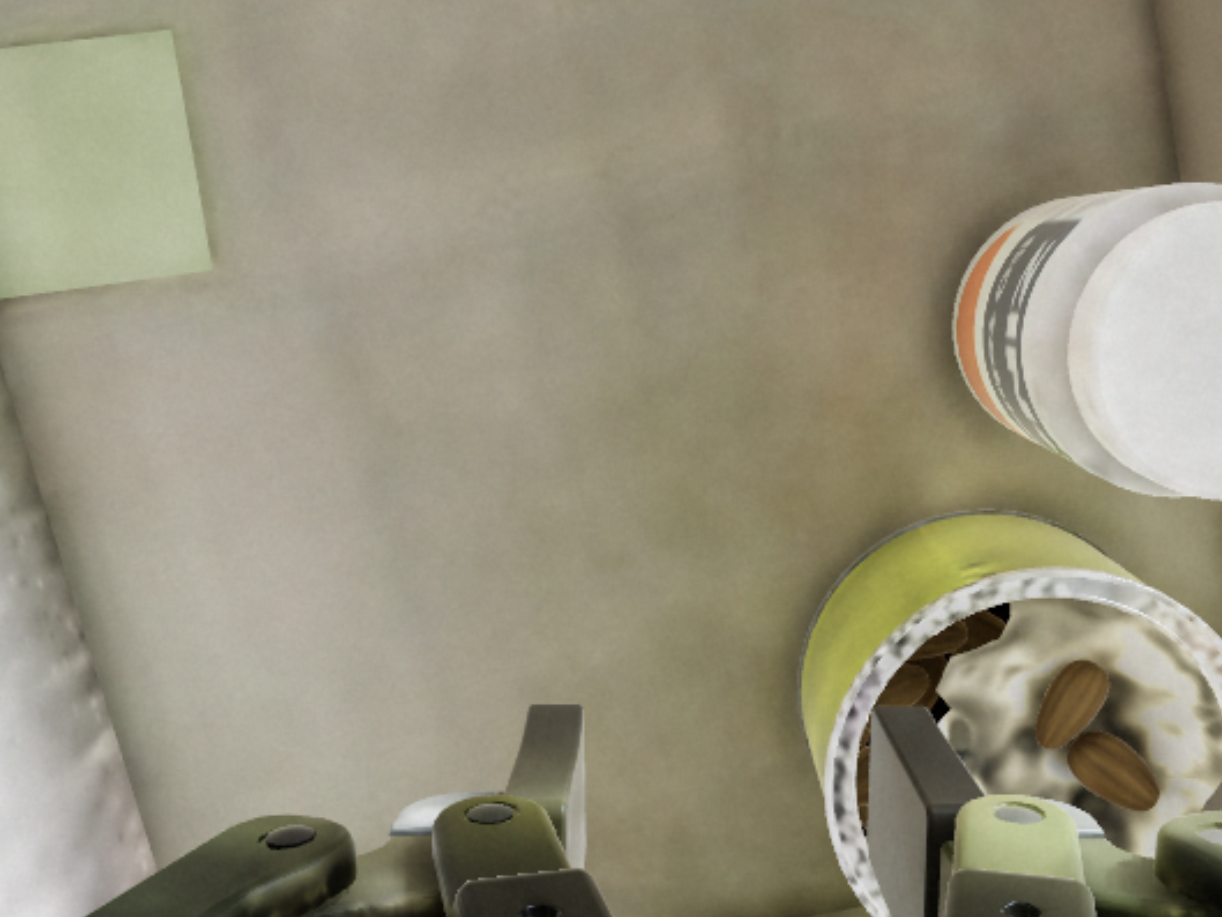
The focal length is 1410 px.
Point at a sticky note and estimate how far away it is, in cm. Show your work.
Position in the image: (93, 109)
Opposite edges: (53, 41), (95, 285)
Size in the image = √((95 − 53)² + (285 − 41)²) = 248 px
Actual size ≈ 5.2 cm
Depth = focal length × actual size ÷ size in the image = 1410 × 5.2 ÷ 248 = 29.6 cm
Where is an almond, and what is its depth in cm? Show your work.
Position in the image: (1054, 724)
Opposite edges: (1041, 746), (1097, 663)
Size in the image = √((1097 − 1041)² + (746 − 663)²) = 100 px
Actual size ≈ 2.0 cm
Depth = focal length × actual size ÷ size in the image = 1410 × 2.0 ÷ 100 = 28.2 cm
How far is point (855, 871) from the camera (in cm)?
27.4
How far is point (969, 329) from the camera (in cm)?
29.1
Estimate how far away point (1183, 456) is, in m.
0.221
